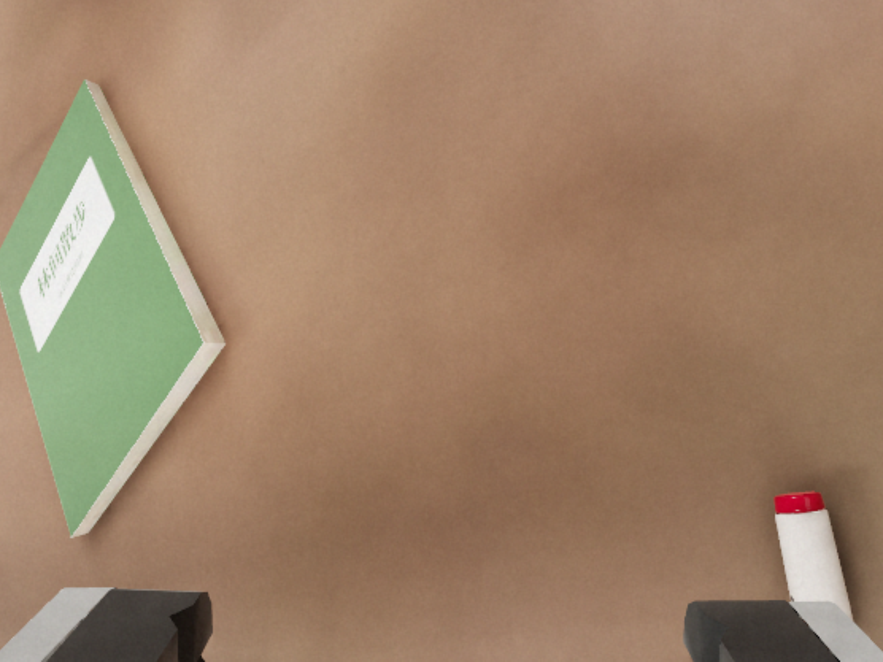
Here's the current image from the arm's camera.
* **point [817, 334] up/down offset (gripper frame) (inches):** 0.4 up
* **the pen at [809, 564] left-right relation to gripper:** right
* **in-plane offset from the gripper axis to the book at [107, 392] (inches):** 7.8 left, then 2.3 down
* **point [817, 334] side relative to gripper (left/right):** right
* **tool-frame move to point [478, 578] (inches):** 0.5 right, then 3.7 down, then 8.3 forward
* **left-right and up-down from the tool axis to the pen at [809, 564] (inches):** 3.9 right, then 2.0 down
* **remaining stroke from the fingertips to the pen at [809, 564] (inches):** 5.1
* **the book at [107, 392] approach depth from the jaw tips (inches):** 14.6
